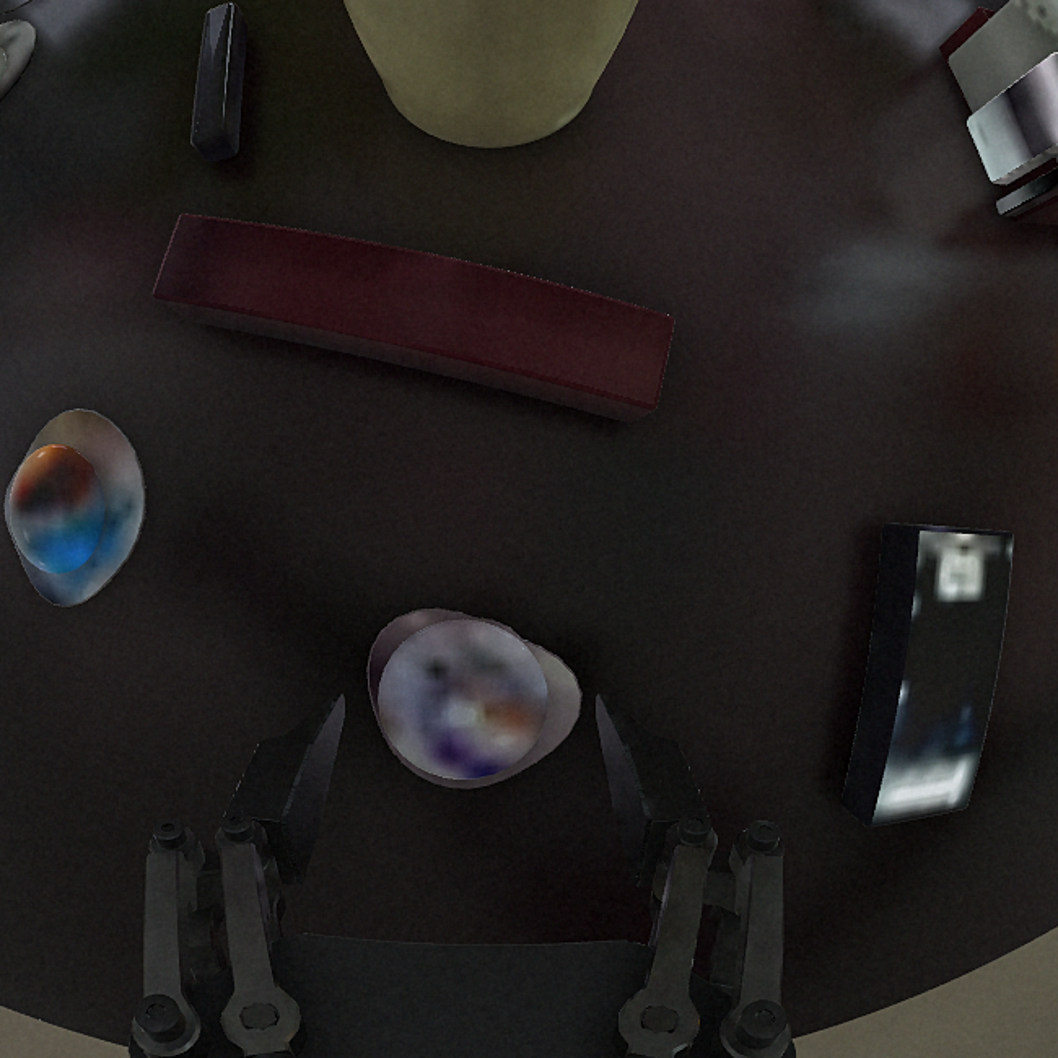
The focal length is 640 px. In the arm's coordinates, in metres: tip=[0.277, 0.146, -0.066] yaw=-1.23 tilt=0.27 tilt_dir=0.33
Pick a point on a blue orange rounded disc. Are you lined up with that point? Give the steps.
Blue orange rounded disc: at (87, 528)
Going straight down, the gripper lands at: (470, 685)
Gap right in the image ≈ -0.129 m
Gap up in the image ≈ 0.045 m
Image right, in the arm's axes = (cos(yaw), sin(yaw)) = (cos(-1.23), sin(-1.23)) = (0.334, -0.942)
Image up, in the arm's axes = (-sin(yaw), cos(yaw)) = (0.942, 0.334)
Move = gap right × image right + gap up × image up = -0.129 × (0.334, -0.942) + 0.045 × (0.942, 0.334) = (-0.001, 0.137) m
New position = tip + move = (0.277, 0.146) + (-0.001, 0.137) = (0.276, 0.283) m
Distance to move = √((-0.001)² + 0.137²) = 0.137 m
Lined up (within 0.02 m)? 0.137 ≥ 0.02, so no
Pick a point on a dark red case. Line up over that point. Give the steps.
Dark red case: at (599, 350)
Going straight down, the gripper lands at: (470, 685)
Gap right in the image ≈ 0.033 m
Gap up in the image ≈ 0.094 m
Image right, in the arm's axes = (cos(yaw), sin(yaw)) = (cos(-1.23), sin(-1.23)) = (0.334, -0.942)
Image up, in the arm's axes = (-sin(yaw), cos(yaw)) = (0.942, 0.334)
Move = gap right × image right + gap up × image up = 0.033 × (0.334, -0.942) + 0.094 × (0.942, 0.334) = (0.100, 0.000) m
New position = tip + move = (0.277, 0.146) + (0.100, 0.000) = (0.377, 0.146) m
Distance to move = √(0.100² + 0.000²) = 0.100 m
Already lined up (within 0.02 m)? 0.100 ≥ 0.02, so no
